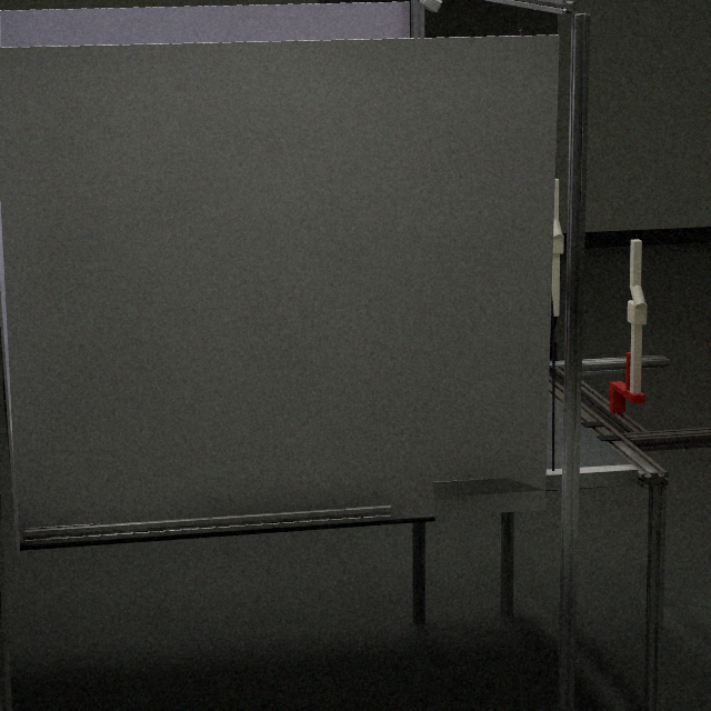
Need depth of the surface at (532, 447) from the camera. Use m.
4.21 m.
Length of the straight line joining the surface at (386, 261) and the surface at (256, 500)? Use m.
0.56 m.
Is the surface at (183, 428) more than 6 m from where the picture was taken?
No.
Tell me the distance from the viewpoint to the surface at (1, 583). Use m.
4.04 m.
